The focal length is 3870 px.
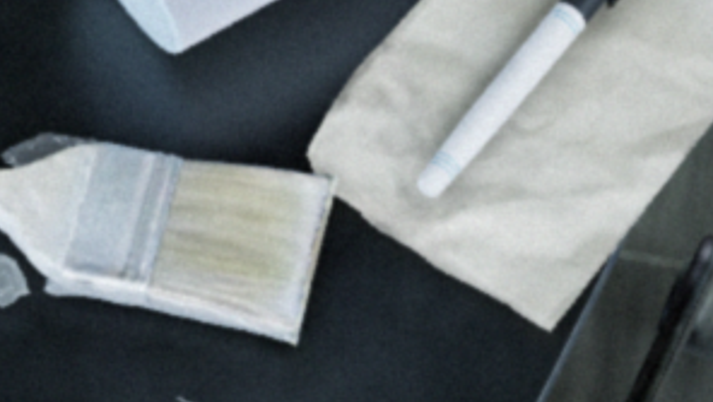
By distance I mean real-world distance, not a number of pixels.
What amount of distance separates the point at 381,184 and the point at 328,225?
0.075 ft

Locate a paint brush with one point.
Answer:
(251, 217)

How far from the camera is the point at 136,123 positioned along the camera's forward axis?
1.304 meters

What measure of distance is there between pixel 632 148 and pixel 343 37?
0.107 m

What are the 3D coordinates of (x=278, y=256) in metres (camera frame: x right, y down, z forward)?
(-0.026, 0.018, 1.269)

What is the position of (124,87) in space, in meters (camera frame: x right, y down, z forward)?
(-0.079, -0.038, 1.311)

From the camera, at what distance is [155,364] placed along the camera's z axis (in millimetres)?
1261

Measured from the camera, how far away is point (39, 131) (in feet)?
4.272

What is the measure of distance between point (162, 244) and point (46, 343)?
49mm

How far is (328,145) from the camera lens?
1.296 m

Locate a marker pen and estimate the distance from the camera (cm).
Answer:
(502, 99), 129.4 cm

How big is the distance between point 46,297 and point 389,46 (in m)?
0.147

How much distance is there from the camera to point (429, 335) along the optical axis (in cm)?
126.9

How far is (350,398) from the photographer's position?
1.257 meters

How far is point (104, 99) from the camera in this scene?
130.8 cm

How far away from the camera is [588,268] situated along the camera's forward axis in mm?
1278
